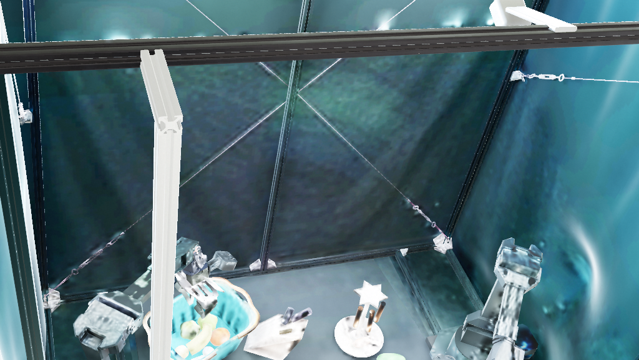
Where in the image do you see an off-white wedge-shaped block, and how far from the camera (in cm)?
(265, 342), 195.6 cm

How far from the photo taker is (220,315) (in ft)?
6.725

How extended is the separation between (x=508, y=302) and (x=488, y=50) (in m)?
0.978

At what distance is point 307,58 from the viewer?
0.750m

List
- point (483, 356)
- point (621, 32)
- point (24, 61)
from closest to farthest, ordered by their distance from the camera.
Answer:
point (24, 61) → point (621, 32) → point (483, 356)

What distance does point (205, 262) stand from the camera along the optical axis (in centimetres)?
175.7

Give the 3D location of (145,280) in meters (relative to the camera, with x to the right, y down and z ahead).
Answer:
(-0.364, 0.209, 1.563)

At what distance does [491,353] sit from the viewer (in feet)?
5.342

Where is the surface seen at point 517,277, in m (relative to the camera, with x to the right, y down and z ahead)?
(0.451, 0.221, 1.705)

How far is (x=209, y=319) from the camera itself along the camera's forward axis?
2.001 m

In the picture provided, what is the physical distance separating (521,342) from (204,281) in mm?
896

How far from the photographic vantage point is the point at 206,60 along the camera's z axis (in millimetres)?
713

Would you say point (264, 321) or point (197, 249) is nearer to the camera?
point (197, 249)

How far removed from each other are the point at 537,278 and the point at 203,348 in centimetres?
87.2

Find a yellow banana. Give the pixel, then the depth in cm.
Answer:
(204, 339), 194.4 cm

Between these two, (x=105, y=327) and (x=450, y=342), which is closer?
(x=105, y=327)

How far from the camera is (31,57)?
653 mm

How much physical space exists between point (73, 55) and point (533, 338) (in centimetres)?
171.2

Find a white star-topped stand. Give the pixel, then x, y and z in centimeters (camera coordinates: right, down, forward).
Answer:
(365, 294), at (11.9, 29.8, 195.3)

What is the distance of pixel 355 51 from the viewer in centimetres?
76.4
